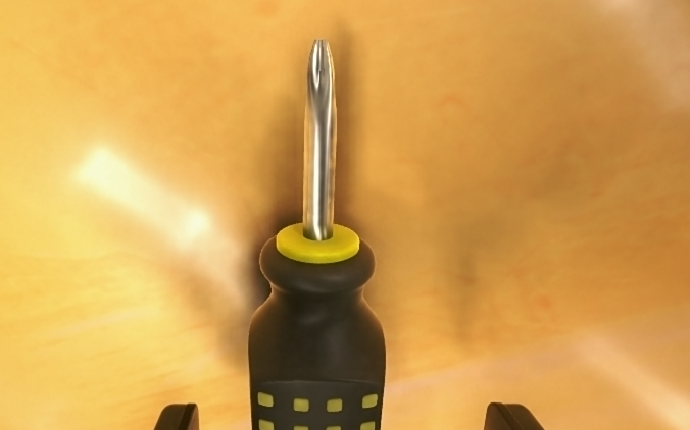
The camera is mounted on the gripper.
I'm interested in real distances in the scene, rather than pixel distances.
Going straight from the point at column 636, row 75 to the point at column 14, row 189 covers 14.6 cm.
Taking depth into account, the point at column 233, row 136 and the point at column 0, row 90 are 5.3 cm apart.
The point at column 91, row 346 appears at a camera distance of 9.2 cm.
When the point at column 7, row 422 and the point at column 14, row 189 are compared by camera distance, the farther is the point at column 7, row 422.
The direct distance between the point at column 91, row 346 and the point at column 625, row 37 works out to 15.0 cm.
